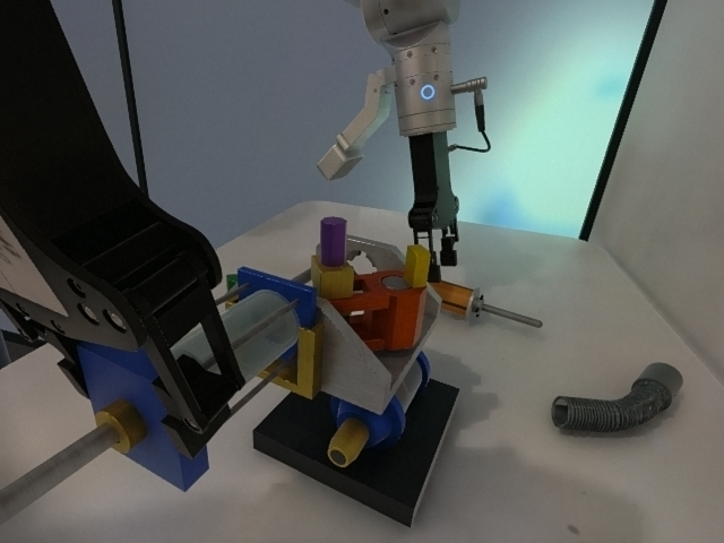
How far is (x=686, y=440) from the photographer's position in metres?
0.301

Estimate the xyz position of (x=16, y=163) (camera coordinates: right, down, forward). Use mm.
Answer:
(-65, -20, 74)

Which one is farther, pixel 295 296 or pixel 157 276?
pixel 295 296

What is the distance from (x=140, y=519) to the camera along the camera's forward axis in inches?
8.46

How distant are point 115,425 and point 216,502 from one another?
0.127m

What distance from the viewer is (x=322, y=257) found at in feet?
0.684

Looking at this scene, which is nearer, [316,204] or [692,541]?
[692,541]

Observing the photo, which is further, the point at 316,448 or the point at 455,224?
the point at 455,224

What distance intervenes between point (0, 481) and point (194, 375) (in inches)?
8.41

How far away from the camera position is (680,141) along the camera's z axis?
1.802 feet

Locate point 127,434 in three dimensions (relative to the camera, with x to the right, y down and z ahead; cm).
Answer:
(-7.7, 5.4, 12.9)

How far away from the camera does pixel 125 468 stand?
0.793 ft

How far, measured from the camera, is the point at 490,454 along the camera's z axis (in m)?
0.274

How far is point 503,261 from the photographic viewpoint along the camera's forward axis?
62.0cm

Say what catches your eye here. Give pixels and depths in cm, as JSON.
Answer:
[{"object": "mechanical component", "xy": [359, 413], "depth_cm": 22.7}, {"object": "pin", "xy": [330, 257], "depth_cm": 20.6}, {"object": "slider", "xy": [338, 283], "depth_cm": 20.8}, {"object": "yoke", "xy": [391, 318], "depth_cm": 22.5}, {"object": "orange cylinder", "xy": [468, 299], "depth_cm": 42.4}, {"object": "dark grey ribbed pipe", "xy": [666, 378], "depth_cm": 32.3}]

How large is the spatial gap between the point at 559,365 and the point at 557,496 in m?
0.153

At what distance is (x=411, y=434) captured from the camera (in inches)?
10.26

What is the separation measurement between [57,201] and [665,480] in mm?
361
